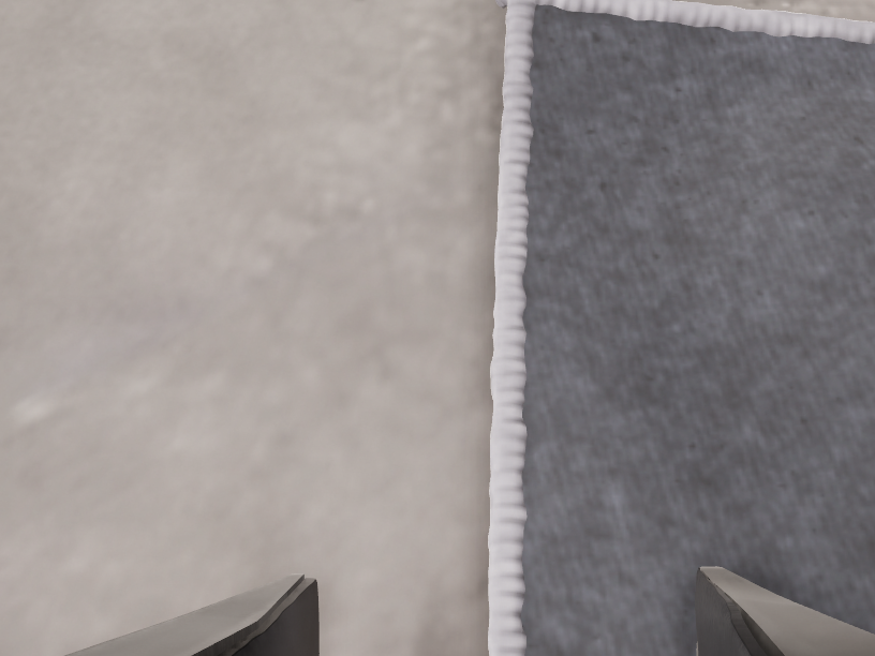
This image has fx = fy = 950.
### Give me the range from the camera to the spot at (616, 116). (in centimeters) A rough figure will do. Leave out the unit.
17

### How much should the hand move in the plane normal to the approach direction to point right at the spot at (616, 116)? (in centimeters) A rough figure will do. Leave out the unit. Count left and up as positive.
-2, 6

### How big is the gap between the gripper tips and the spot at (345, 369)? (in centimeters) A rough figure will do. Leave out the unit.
6

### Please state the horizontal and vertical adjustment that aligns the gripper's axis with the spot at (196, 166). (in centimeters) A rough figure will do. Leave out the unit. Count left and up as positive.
6, 5

